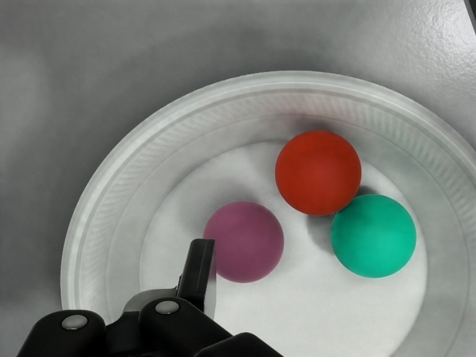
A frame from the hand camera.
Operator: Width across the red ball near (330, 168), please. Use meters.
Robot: It measures about 0.038 m.
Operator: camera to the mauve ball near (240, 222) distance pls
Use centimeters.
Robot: About 24.3 cm.
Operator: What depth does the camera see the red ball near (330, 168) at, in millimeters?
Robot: Around 229 mm.
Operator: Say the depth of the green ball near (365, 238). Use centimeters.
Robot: Estimated at 23.8 cm.
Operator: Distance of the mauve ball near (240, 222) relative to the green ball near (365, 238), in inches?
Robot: roughly 2.2 in
